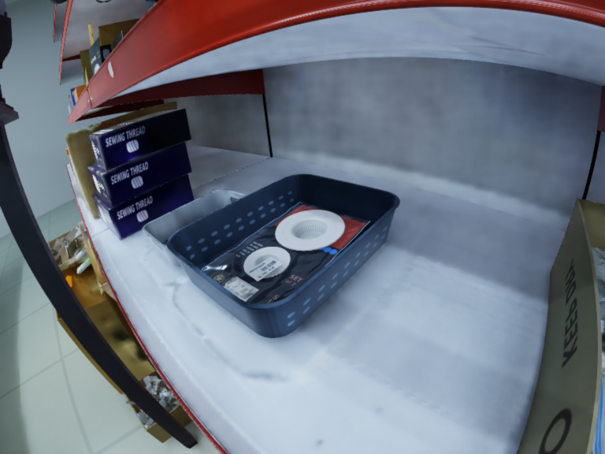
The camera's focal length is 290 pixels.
is the cardboard box at (561,394) more distant from the lens than the thread box at (129,141)
1) Yes
2) No
2
How long would a straight line from pixel (285,8) to the thread box at (129,141) be?
1) 28.0 cm
2) 54.1 cm
2
how far away is pixel (339,79) from the camera in this shot
1) 64.5 cm
2) 91.5 cm
1
How far does the camera sit from pixel (124,5)?
1) 33.9 cm
2) 60.7 cm
3) 18.9 cm
4) 10.6 cm
2
Depth-wise, pixel (287,449) or pixel (285,8): which comes first?
1) pixel (285,8)
2) pixel (287,449)
1
Of pixel (541,259) and pixel (373,37), which sits deeper in the scene?
1) pixel (373,37)
2) pixel (541,259)
2
